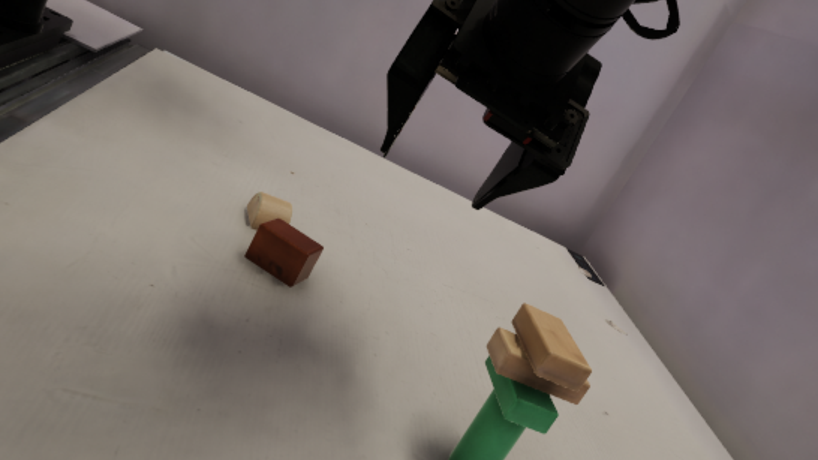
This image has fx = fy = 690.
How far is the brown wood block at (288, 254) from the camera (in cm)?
52.5
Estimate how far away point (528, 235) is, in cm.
108.8
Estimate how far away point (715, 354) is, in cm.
82.1
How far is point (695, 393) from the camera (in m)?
0.822
